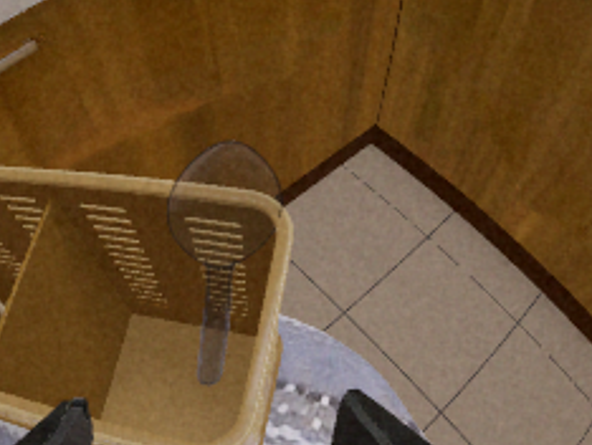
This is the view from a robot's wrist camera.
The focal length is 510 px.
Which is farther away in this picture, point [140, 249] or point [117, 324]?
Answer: Point [117, 324]
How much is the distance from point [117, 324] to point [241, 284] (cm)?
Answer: Approximately 9.4 cm
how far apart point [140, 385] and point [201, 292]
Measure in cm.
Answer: Approximately 7.9 cm
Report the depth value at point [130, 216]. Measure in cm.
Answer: Approximately 19.4 cm
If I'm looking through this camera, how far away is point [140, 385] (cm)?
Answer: Approximately 27.6 cm
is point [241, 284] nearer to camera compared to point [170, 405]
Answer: Yes
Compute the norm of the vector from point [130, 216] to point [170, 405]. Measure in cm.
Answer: Approximately 13.4 cm
